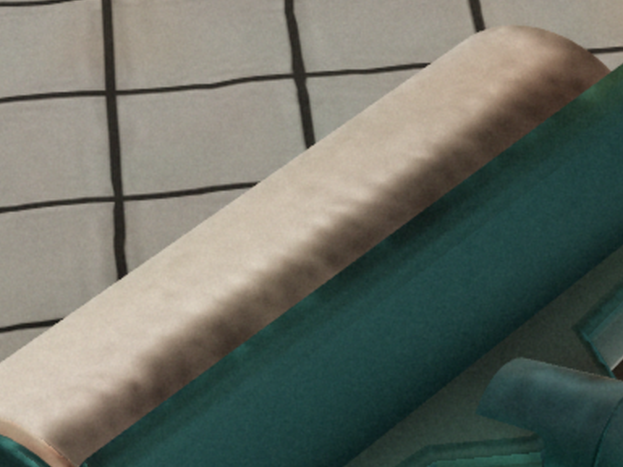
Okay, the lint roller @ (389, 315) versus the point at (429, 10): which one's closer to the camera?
The lint roller @ (389, 315)
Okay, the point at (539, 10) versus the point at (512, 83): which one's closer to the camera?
The point at (512, 83)
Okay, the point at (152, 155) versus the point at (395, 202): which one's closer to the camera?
The point at (395, 202)
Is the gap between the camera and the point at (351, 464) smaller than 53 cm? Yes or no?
No
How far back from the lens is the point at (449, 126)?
73.2 cm
